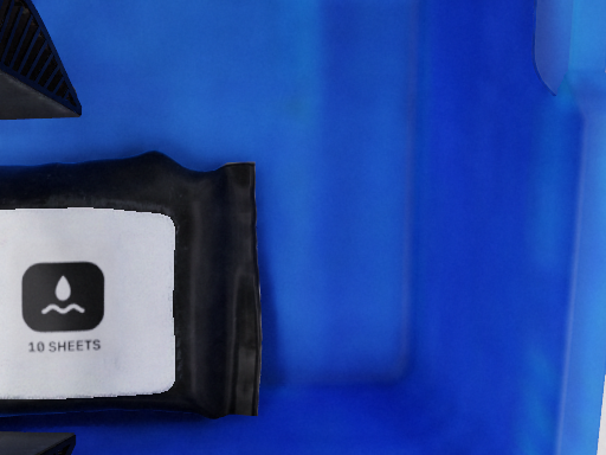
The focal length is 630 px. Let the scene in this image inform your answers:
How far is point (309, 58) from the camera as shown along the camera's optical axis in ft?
0.679

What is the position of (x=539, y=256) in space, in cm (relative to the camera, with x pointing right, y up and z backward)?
(5.8, -0.7, -15.4)

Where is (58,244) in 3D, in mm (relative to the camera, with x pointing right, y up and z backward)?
(-69, -5, -178)

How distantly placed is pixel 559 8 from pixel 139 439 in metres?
0.162

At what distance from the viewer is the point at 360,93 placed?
210 millimetres

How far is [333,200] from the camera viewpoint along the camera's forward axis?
21.3cm

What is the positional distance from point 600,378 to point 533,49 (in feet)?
0.258

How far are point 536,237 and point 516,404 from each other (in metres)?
0.044

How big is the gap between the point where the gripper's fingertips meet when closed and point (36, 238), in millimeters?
18

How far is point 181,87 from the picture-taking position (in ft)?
0.670

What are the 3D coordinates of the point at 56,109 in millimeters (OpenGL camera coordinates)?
(-66, 32, -168)

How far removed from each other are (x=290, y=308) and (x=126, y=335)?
5.8 centimetres

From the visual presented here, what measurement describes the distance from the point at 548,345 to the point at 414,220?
73mm

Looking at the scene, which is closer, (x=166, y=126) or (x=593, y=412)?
(x=593, y=412)

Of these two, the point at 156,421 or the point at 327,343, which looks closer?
the point at 156,421

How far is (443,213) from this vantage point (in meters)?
0.198

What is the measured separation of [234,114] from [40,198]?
0.066 meters

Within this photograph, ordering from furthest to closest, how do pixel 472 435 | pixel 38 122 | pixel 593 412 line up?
1. pixel 38 122
2. pixel 472 435
3. pixel 593 412

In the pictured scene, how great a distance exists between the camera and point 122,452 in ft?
0.592

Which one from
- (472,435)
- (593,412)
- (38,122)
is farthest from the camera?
(38,122)

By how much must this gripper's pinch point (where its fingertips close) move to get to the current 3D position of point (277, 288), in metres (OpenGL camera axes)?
(0.064, -0.007, -0.024)

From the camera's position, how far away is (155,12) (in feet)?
0.658

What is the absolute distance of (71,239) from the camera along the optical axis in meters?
0.179

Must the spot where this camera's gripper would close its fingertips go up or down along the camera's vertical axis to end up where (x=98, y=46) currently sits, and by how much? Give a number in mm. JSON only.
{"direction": "up", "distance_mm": 71}

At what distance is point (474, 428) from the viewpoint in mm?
181

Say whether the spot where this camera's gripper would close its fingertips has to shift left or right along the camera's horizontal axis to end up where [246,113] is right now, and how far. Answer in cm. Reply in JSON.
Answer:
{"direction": "right", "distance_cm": 5.4}

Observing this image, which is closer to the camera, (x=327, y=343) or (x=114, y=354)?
(x=114, y=354)
